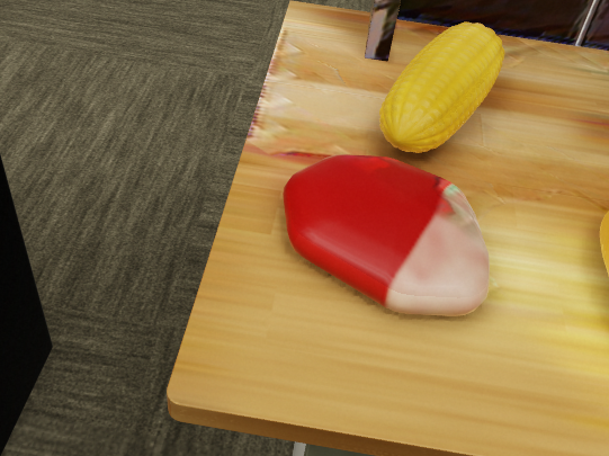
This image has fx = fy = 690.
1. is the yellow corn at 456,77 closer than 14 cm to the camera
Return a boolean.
false
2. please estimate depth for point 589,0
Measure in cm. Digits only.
35
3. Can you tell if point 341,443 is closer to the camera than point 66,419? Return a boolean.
true
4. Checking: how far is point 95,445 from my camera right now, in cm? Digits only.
77
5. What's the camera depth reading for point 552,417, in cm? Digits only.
21
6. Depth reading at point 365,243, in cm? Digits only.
23
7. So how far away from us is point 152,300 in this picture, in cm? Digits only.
93
